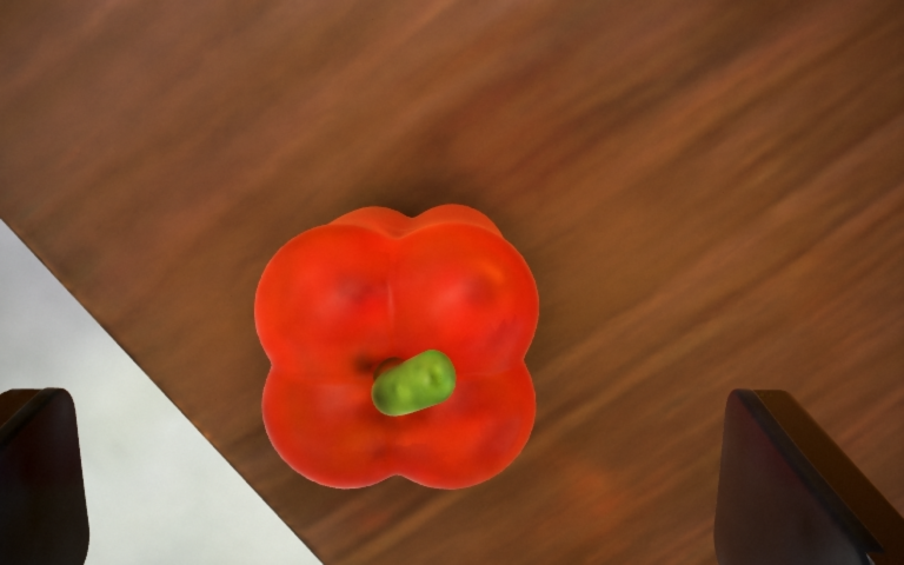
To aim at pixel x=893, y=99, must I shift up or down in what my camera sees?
up

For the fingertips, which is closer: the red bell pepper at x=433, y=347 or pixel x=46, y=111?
the red bell pepper at x=433, y=347

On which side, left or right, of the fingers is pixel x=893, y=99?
right

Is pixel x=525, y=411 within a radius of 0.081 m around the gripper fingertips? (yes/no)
yes

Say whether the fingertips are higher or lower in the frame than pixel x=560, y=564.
higher

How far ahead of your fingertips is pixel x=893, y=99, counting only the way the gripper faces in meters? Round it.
~0.08 m

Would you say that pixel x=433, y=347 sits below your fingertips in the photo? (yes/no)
no

